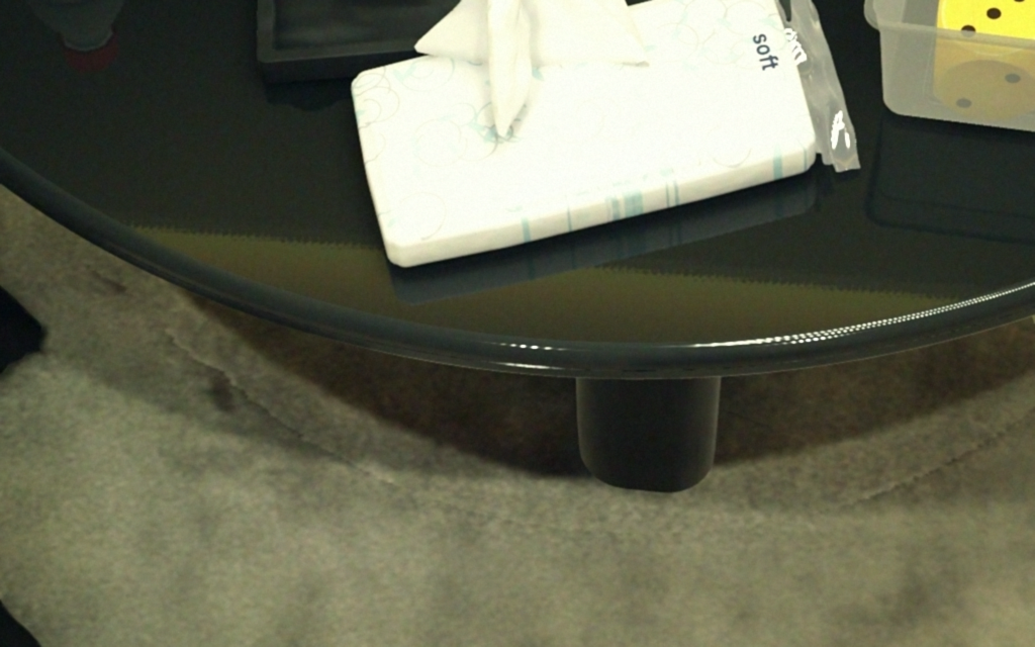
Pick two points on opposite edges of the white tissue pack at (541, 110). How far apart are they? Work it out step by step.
True size ≈ 22.2 cm
Edge pixels: (361, 151), (828, 46)
Size in pixels = √((828 - 361)² + (151 - 46)²) = 479 px
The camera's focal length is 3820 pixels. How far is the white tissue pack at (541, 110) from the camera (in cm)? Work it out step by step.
Depth = focal length × true size / size in pixels = 3820 × 22.2 / 479 = 177.0 cm
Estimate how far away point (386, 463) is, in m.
2.156
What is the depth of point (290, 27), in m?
1.797
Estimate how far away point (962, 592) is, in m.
2.084
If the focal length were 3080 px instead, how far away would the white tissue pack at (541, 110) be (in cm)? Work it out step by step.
Depth = focal length × true size / size in pixels = 3080 × 22.2 / 479 = 142.7 cm
